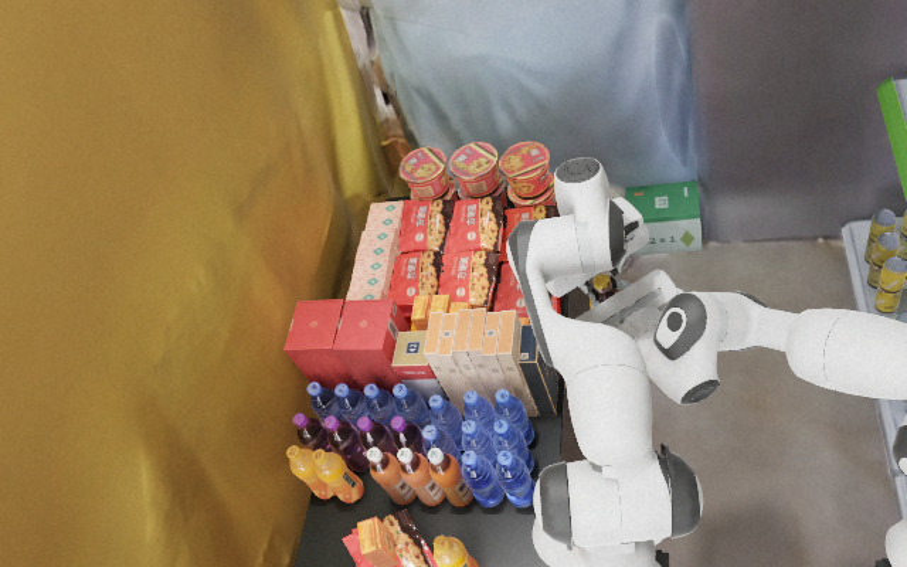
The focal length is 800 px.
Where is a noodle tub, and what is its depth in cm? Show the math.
Location: (533, 163)
Edges: (524, 141), (524, 199)
Size in pixels = 199 - 141 = 58 px
Physical size ≈ 15.6 cm
Distance = focal length * physical size / size in pixels = 800 * 15.6 / 58 = 215.2 cm
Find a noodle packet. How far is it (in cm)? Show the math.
Location: (479, 216)
Edges: (450, 225), (502, 222)
Size in pixels = sqrt((502 - 450)^2 + (225 - 222)^2) = 52 px
Physical size ≈ 14.1 cm
Distance = focal length * physical size / size in pixels = 800 * 14.1 / 52 = 216.9 cm
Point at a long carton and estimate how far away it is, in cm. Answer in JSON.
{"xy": [461, 347], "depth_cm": 173.3}
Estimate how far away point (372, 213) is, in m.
2.328
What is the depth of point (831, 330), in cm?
105.3
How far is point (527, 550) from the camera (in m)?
1.728
